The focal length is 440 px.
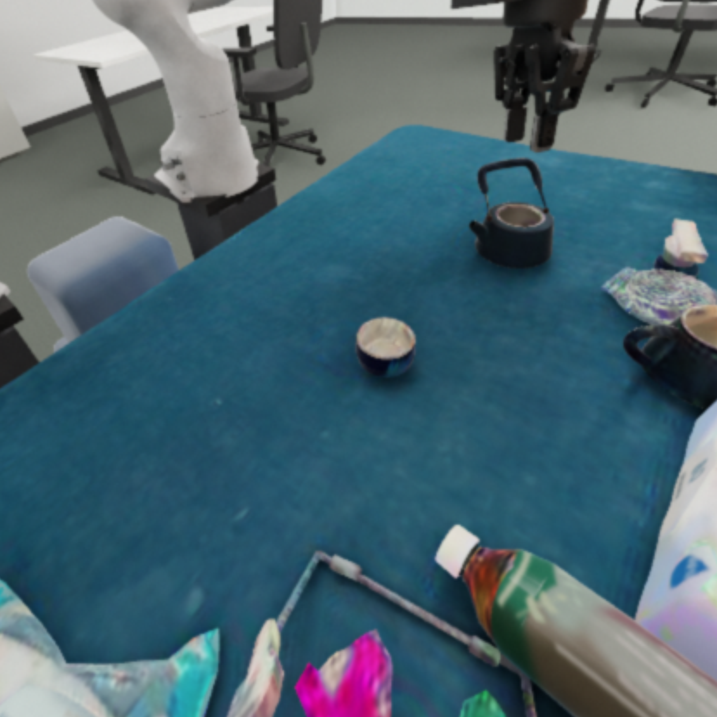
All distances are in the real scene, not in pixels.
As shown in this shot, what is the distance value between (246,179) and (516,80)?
46.2 cm

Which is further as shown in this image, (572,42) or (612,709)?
(572,42)

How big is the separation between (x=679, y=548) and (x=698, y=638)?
4.9cm

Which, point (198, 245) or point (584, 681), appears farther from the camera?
point (198, 245)

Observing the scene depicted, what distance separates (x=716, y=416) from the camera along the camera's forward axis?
1.356ft

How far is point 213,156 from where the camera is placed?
677 mm

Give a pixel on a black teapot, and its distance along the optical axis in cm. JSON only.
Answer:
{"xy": [522, 224], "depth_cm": 65.4}

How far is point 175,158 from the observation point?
2.252 ft

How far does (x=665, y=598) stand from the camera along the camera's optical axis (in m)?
0.326

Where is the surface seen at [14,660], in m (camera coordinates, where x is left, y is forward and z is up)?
(0.230, 0.289, -0.185)

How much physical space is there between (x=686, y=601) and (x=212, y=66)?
765 mm

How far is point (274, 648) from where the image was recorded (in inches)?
11.05

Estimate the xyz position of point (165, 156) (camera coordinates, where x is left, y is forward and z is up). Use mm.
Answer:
(385, 734, 402)

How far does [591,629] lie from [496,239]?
0.433 m

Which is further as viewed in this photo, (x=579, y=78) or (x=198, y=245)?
(x=198, y=245)

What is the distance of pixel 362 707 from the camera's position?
0.925ft

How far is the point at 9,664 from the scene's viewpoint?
287 mm

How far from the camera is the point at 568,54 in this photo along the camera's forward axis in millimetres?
400
